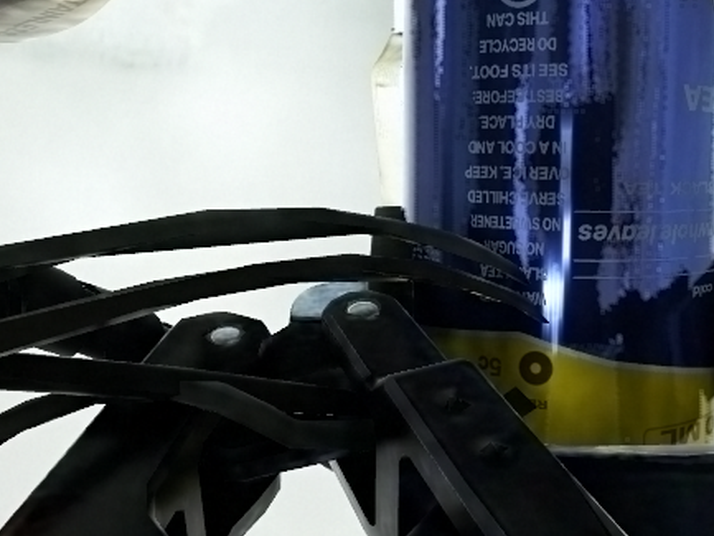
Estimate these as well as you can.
Of pixel (645, 93) and pixel (78, 315), the lower depth value goes to pixel (78, 315).
Straight-line distance, pixel (386, 409) to pixel (703, 485): four centimetres.
Between pixel (515, 243) and pixel (703, 485), the lens is nearest to pixel (703, 485).
The estimated depth of pixel (391, 329) from the camera is twelve centimetres.
Pixel (619, 45) lies at roughly twelve centimetres from the camera.
